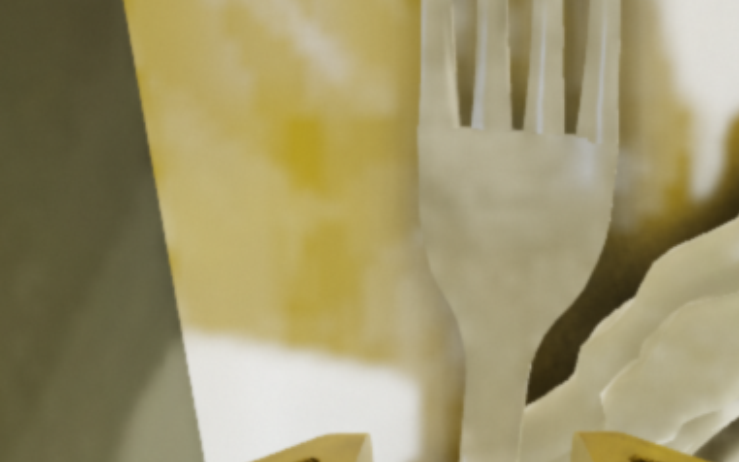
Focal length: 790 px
What is the depth value of the fork at (534, 245)? (Unit: m) Answer: 0.096 m
What distance is the spot at pixel (452, 278) from the camera at? (Unit: m) Answer: 0.099 m
How far is the spot at pixel (198, 230) from where the picture was taken? (Unit: m) Answer: 0.120 m
Please report the distance between the lens and the spot at pixel (88, 49). (Unit: m) Answer: 0.101 m
What's the distance from my viewpoint to the spot at pixel (84, 278)? (Unit: m) Answer: 0.106 m
For the log: distance between the fork at (534, 245) and the spot at pixel (33, 363)? (Unit: m) Answer: 0.063 m
